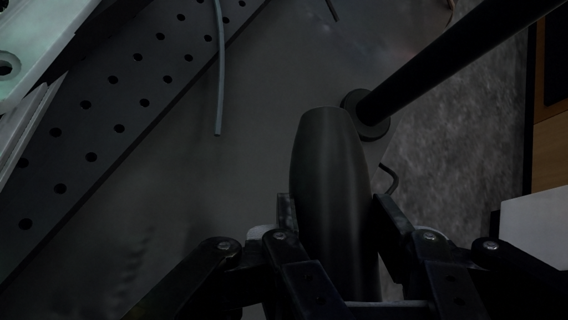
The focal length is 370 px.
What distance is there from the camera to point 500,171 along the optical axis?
5.295ft

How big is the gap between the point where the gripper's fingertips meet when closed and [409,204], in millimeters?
1273

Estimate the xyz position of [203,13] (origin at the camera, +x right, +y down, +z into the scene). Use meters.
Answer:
(-0.064, -0.117, 0.297)

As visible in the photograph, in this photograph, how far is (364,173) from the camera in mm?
166

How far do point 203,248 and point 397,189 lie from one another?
4.349ft

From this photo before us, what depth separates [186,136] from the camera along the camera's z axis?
0.904ft

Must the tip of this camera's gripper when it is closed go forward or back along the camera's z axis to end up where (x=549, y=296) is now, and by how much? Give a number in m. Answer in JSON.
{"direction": "back", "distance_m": 0.071}

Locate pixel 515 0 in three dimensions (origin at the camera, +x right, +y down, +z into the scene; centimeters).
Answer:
(12.2, -8.4, 19.6)

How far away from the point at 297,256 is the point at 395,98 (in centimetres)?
20.8

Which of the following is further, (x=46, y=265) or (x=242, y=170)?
(x=242, y=170)

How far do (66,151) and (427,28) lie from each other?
388 millimetres

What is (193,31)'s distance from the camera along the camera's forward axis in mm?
288

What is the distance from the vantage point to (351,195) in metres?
0.157

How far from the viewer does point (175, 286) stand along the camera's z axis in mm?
99

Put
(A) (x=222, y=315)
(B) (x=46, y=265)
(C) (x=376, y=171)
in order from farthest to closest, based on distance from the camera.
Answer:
(C) (x=376, y=171), (B) (x=46, y=265), (A) (x=222, y=315)

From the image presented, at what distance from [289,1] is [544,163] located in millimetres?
1548

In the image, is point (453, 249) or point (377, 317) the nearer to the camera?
point (377, 317)

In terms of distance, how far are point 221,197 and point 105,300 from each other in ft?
0.317

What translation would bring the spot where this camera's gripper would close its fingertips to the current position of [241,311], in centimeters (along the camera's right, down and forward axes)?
(-3.6, 2.6, -5.0)

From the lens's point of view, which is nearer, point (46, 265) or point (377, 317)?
point (377, 317)

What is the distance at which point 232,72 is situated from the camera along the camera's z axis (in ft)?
1.013

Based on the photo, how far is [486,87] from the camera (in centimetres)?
178.5

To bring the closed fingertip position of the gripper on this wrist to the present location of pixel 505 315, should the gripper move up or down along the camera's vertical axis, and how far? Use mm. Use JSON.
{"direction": "down", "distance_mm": 26}

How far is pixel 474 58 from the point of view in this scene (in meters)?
0.233

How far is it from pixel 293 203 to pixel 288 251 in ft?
0.135

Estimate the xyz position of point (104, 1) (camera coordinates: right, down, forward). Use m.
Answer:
(-0.106, -0.093, 0.219)

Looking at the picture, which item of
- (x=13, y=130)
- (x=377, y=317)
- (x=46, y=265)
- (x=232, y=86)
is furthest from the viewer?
(x=232, y=86)
